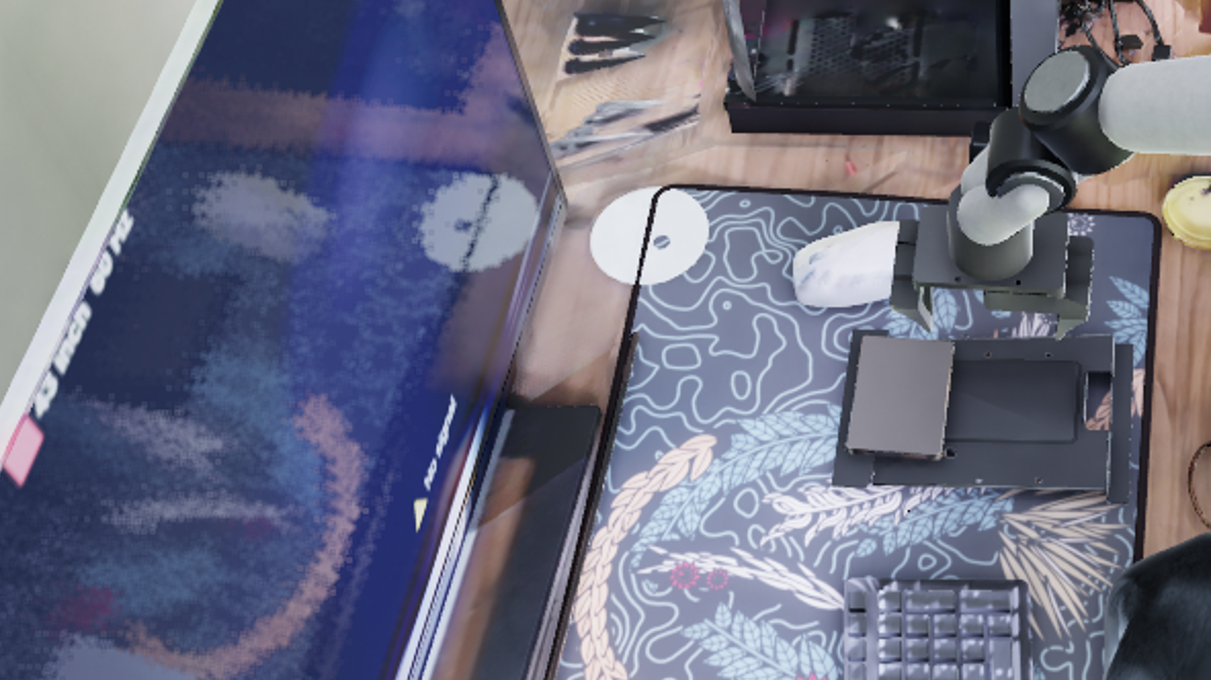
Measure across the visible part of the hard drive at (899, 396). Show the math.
Real size ≈ 6.9 cm
Endpoints: (854, 393), (946, 401)
Size in the image = √((946 − 854)² + (401 − 393)²) = 92 px
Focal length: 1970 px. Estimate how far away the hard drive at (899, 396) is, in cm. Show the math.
Distance = focal length × real size / size in the image = 1970 × 6.9 / 92 = 147.8 cm
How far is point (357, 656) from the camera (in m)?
1.275
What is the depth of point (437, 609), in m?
1.409
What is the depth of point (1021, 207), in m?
1.236
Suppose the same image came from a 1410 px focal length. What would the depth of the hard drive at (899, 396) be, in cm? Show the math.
Distance = focal length × real size / size in the image = 1410 × 6.9 / 92 = 105.8 cm
